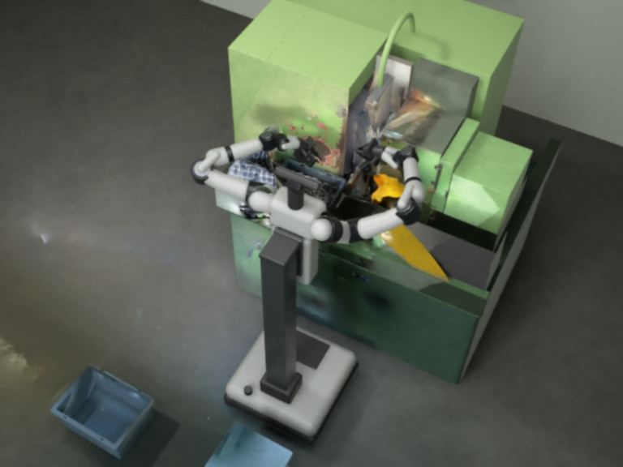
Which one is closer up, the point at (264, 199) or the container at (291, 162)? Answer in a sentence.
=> The point at (264, 199) is the nearer one.
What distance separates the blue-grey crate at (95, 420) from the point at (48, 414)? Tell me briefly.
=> Around 0.23 metres.
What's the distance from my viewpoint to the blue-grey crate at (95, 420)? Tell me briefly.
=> Estimated at 3.96 metres.
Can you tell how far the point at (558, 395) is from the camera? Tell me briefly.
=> About 4.09 metres.
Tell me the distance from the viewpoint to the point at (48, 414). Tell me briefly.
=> Close to 3.97 metres.
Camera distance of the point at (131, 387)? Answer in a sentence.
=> The point at (131, 387) sits about 3.88 metres away.
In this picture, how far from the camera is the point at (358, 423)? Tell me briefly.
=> Roughly 3.97 metres.
